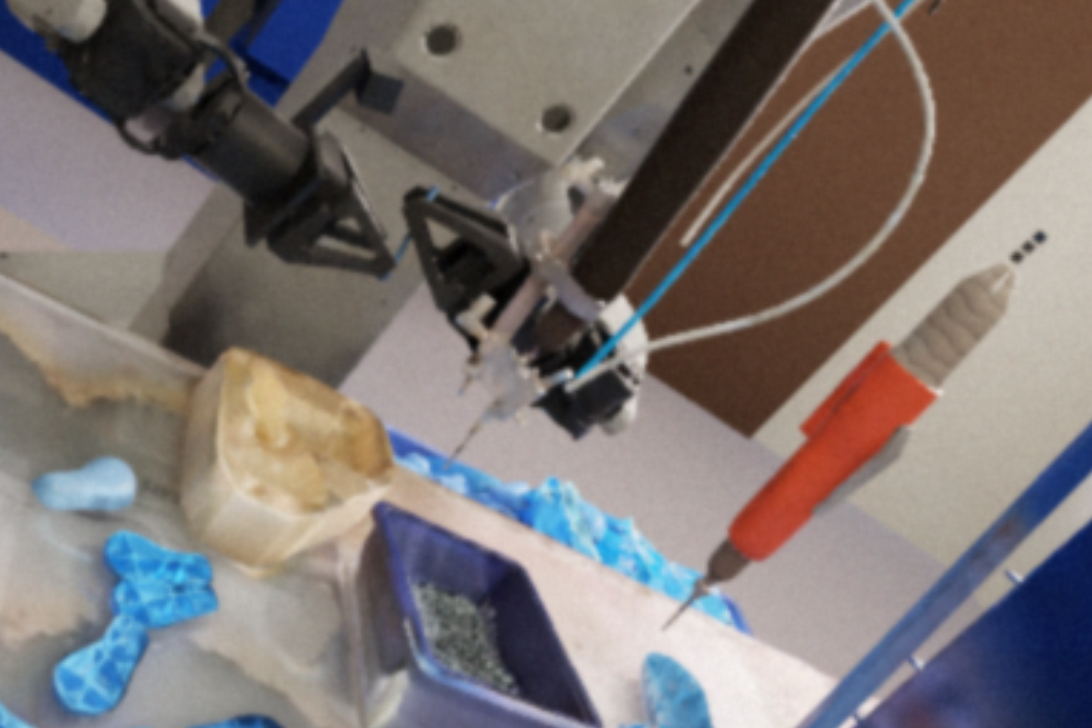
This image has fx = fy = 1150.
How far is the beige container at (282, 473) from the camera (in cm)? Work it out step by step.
Actual size ≈ 14.6 cm
Edges: (189, 427), (363, 514)
Size in the image = √((363 - 189)² + (514 - 427)²) = 195 px
Depth = focal length · actual size / size in the image = 1150 · 14.6 / 195 = 86.1 cm
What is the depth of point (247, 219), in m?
0.732
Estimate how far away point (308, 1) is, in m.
2.680
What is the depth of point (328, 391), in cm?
92.2
